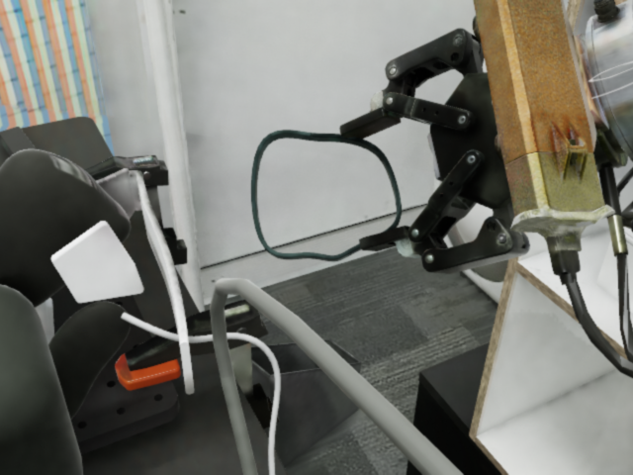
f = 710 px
[request] what's the real distance the spot at pixel (554, 315) to the spot at pixel (500, 404)
A: 71 millimetres B: 297 millimetres C: 35 millimetres D: 145 millimetres
[reply] D
[request] When you look at this photo, can you tell me which of the two, the spot at pixel (184, 213) or the spot at pixel (228, 157), is positioned farther away from the camera that took it?
A: the spot at pixel (184, 213) B: the spot at pixel (228, 157)
[reply] B
[request] Estimate how far the spot at pixel (184, 213) lies from the spot at pixel (228, 157) in the physical scene.
A: 261 millimetres B: 557 millimetres
[reply] B
[request] the spot at pixel (554, 315) vs the spot at pixel (49, 220), which is further away
A: the spot at pixel (49, 220) B: the spot at pixel (554, 315)
[reply] B
[request] how about the spot at pixel (315, 263), is it farther than 3000 millimetres from the camera
A: No B: Yes
[reply] A
[request] What's the range from the camera to the spot at pixel (611, 323)?
A: 1695 millimetres B: 1083 millimetres C: 691 millimetres
[reply] C
[request] Along the viewing direction, how far away is the spot at pixel (500, 404)?
A: 622 millimetres B: 930 millimetres
[reply] B
